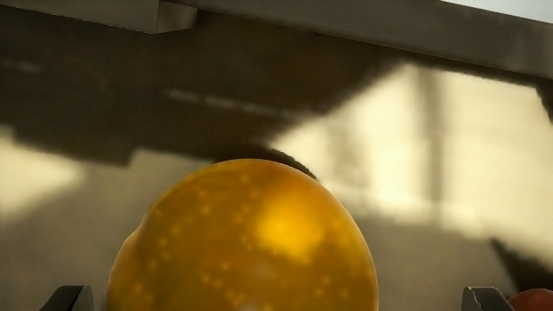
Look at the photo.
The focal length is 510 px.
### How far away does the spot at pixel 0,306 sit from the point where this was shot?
It's 151 millimeters away.

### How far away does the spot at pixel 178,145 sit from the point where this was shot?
It's 139 millimeters away.

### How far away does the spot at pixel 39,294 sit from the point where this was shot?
It's 150 millimeters away.

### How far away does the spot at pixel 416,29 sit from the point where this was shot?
It's 85 millimeters away.

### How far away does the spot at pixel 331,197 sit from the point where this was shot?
It's 114 millimeters away.

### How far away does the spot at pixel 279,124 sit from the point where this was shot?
It's 138 millimeters away.

